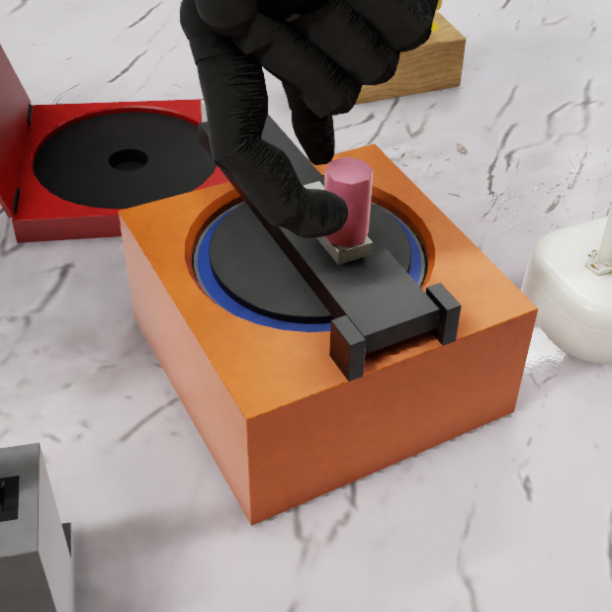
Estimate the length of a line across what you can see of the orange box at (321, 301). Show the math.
Physical size ≈ 17.0 cm
Edge pixels: (173, 385), (456, 226)
Apparent size = √((456 - 173)² + (385 - 226)²) = 325 px
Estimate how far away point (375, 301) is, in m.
0.436
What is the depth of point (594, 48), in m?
0.856
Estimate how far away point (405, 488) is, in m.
0.480
